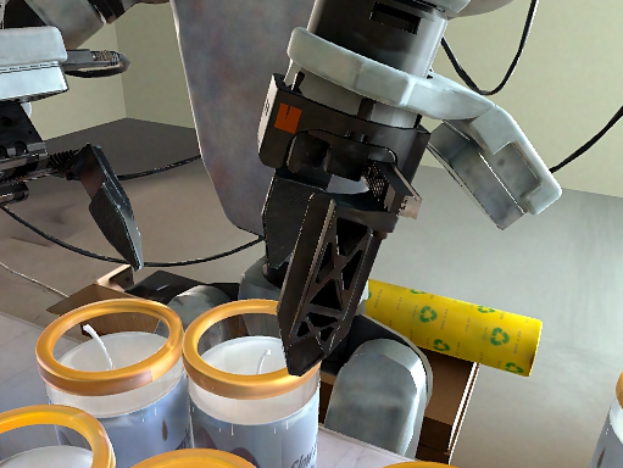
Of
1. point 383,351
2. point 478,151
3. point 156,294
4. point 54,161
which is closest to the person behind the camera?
point 478,151

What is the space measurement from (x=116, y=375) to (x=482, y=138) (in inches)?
7.16

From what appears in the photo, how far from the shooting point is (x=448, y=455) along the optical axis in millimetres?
809

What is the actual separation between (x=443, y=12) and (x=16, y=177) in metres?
0.245

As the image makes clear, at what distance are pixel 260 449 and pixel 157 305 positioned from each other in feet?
0.306

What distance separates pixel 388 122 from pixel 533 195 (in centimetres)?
6.8

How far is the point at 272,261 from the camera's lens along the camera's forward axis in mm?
292

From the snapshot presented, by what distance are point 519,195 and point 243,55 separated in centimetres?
28.3

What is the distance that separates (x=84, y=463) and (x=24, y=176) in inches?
6.70

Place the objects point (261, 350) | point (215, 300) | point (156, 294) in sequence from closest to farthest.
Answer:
point (261, 350) → point (215, 300) → point (156, 294)

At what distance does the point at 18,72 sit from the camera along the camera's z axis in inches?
9.29

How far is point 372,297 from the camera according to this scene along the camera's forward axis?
3.105 ft

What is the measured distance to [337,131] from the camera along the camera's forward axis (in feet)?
0.636

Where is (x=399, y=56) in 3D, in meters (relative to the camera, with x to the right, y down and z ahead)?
(0.030, -0.061, 0.189)

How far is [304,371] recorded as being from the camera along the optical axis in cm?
21.4

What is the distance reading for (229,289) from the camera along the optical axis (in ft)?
2.163

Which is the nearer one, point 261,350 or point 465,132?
point 465,132

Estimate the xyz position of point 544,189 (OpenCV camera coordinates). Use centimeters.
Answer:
(9.2, -1.7, 21.6)

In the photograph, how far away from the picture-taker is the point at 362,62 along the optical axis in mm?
180

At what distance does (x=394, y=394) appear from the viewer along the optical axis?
1.736 ft

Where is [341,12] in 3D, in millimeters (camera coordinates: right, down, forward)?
(10, -74, 187)

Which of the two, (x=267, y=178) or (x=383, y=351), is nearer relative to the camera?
(x=267, y=178)

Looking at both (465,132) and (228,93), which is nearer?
(465,132)
